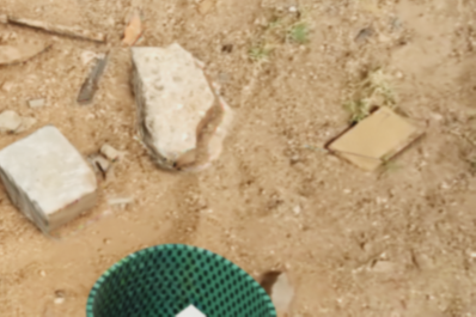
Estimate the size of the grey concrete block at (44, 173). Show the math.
True size ≈ 12.3 cm
Edge pixels: (15, 141), (81, 212)
Size in the image = √((81 - 15)² + (212 - 141)²) = 97 px
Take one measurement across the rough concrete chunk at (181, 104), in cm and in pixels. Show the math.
True size ≈ 9.7 cm
Edge pixels: (136, 106), (215, 104)
Size in the image = √((215 - 136)² + (106 - 104)²) = 79 px
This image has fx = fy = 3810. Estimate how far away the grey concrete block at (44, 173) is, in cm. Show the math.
Depth = focal length × true size / size in the image = 3810 × 12.3 / 97 = 483.1 cm
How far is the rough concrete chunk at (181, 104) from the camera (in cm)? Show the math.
Depth = focal length × true size / size in the image = 3810 × 9.7 / 79 = 467.8 cm
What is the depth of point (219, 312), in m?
4.32
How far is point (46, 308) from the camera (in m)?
4.51
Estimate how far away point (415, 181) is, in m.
4.63
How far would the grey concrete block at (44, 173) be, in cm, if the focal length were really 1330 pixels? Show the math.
Depth = focal length × true size / size in the image = 1330 × 12.3 / 97 = 168.6 cm
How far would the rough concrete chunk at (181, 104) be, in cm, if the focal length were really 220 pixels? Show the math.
Depth = focal length × true size / size in the image = 220 × 9.7 / 79 = 27.0 cm
